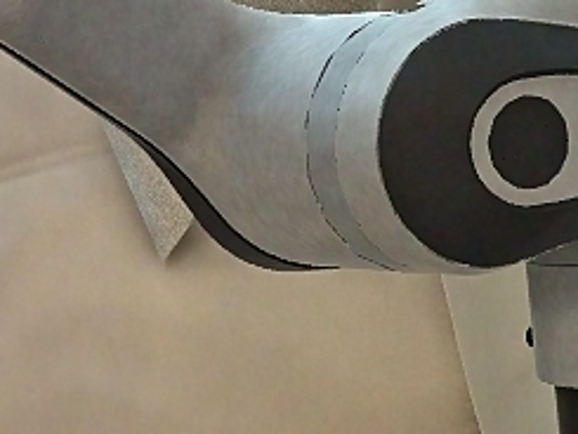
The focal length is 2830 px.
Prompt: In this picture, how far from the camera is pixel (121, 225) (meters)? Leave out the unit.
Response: 1.5

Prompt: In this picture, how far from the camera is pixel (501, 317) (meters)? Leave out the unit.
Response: 1.4

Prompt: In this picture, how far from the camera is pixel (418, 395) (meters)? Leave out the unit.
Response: 1.5

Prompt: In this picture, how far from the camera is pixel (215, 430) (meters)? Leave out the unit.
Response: 1.5

